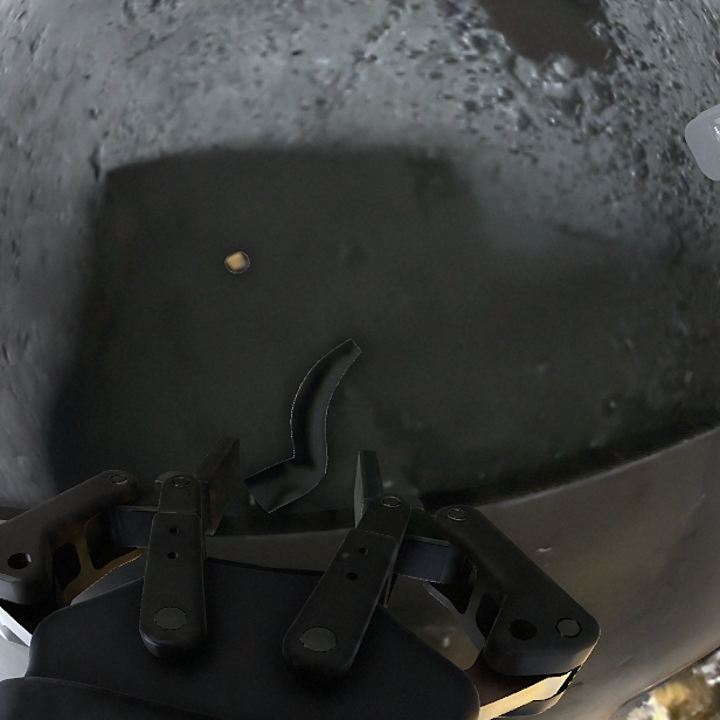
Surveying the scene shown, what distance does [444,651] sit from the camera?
0.798 feet

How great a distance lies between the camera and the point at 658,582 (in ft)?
0.79

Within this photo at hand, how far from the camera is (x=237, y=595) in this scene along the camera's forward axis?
7.2cm

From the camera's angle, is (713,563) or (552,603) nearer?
(552,603)

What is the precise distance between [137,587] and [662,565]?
0.35 m

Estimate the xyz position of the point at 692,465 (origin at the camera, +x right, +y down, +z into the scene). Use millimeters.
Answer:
(233, 79, 215)

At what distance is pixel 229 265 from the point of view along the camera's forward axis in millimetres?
197

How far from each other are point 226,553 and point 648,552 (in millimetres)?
295

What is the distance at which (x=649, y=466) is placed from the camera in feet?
0.70

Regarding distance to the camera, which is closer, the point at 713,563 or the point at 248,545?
the point at 248,545

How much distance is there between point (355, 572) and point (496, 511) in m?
0.16

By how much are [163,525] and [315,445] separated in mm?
135

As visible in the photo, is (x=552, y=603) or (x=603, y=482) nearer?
(x=552, y=603)

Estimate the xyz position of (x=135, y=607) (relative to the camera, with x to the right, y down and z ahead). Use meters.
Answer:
(-0.043, 0.050, 0.062)

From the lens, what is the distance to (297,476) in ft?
0.71

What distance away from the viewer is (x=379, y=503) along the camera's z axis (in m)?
0.11

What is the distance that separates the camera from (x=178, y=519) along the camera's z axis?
0.09 meters
